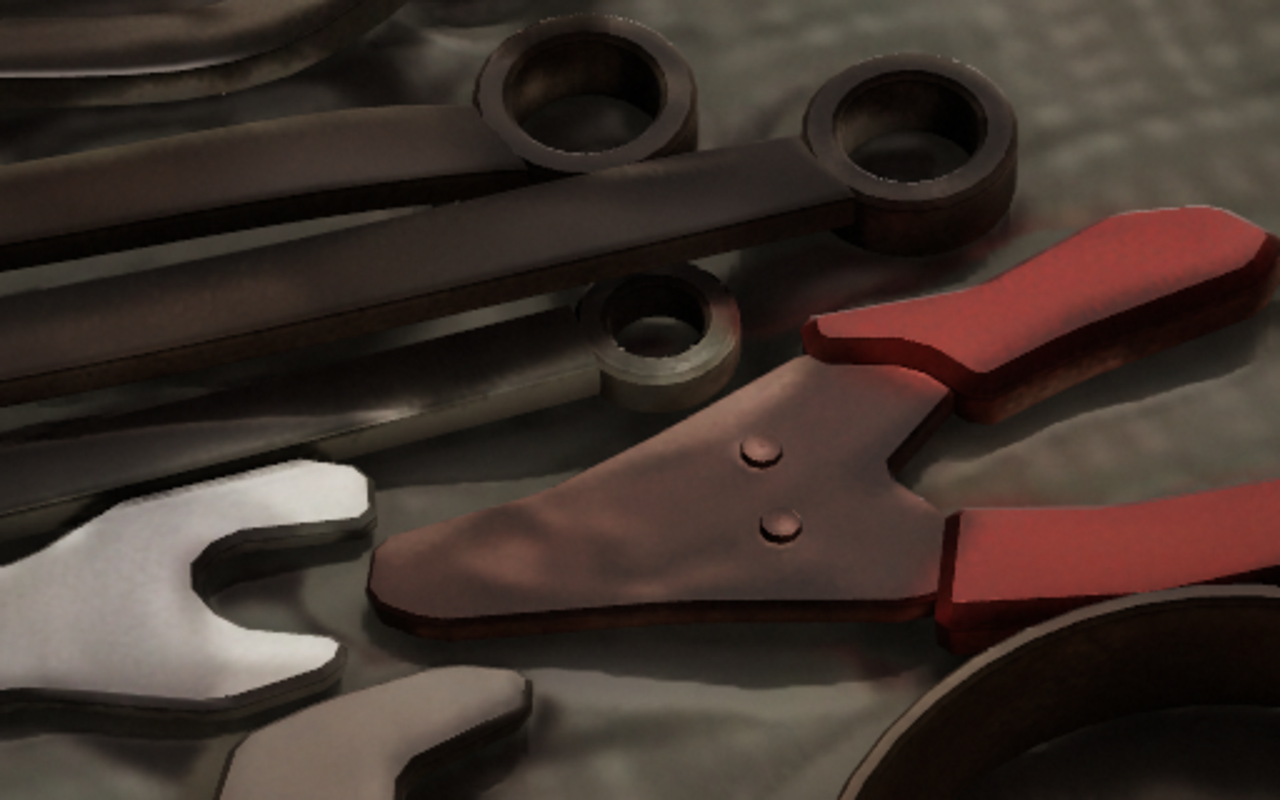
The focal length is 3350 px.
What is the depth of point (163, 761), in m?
0.434
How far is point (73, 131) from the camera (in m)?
0.507
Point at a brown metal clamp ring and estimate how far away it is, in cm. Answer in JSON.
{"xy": [1183, 628], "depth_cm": 42.0}
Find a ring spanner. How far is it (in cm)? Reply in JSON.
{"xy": [38, 221], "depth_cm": 47.2}
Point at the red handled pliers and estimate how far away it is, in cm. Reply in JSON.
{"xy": [811, 518], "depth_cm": 45.1}
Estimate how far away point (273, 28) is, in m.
0.510
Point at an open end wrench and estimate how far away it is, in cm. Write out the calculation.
Pixel: (406, 746)
Edges: (215, 792), (532, 699)
Apparent size = √((532 - 215)² + (792 - 699)²) = 330 px
Real size ≈ 4.3 cm
Depth = focal length · real size / apparent size = 3350 · 4.3 / 330 = 43.7 cm
